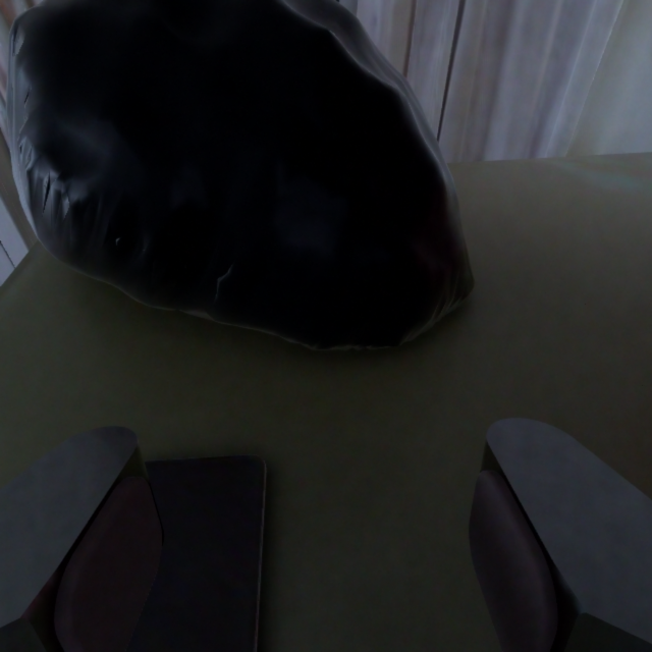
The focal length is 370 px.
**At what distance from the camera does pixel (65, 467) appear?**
8.3 centimetres, roughly.

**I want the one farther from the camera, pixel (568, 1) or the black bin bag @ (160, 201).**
Pixel (568, 1) sits farther back.

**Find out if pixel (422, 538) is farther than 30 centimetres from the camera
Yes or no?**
no

